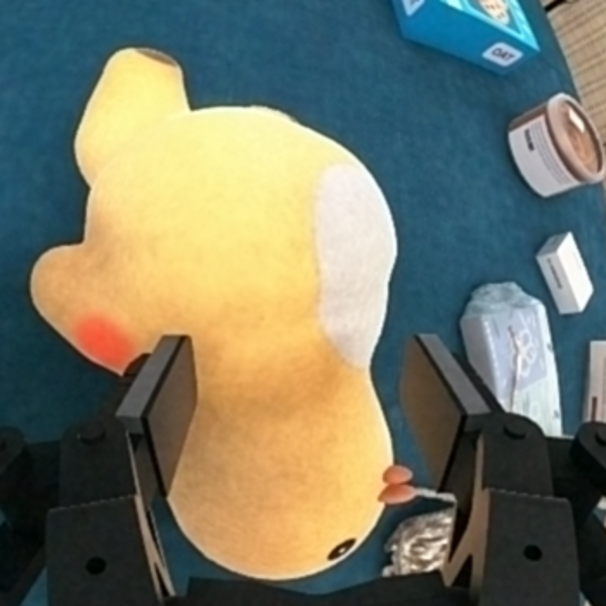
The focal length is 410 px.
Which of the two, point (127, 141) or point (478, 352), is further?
point (478, 352)

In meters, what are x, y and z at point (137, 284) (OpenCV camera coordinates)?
(-0.044, -0.005, 0.104)

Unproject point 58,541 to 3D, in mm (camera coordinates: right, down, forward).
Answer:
(-28, 27, 35)

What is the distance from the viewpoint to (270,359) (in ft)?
0.370

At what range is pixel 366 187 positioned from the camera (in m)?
0.124

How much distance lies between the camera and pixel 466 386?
0.079 m

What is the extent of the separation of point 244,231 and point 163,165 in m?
0.032

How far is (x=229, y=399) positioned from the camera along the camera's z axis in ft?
0.385

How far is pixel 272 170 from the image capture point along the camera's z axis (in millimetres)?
105

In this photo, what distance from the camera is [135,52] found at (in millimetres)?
140

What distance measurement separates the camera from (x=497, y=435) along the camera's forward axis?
0.206 feet

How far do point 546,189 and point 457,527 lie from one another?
14.06 inches

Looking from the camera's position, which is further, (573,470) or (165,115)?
(165,115)

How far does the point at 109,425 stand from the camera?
64 mm

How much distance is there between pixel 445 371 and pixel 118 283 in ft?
0.290

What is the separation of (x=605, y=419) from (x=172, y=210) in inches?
16.57

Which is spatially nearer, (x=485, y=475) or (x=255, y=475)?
(x=485, y=475)
